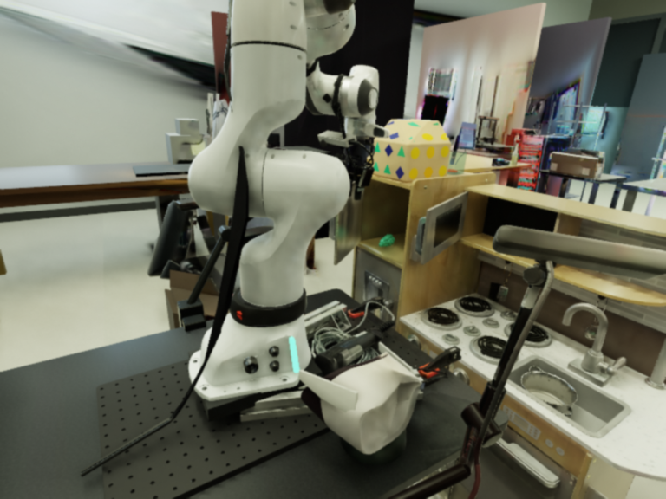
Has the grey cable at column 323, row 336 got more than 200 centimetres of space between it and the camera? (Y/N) N.
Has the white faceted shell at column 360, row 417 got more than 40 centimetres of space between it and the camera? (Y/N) Y.
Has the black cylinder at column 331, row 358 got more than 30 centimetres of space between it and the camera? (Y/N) Y.
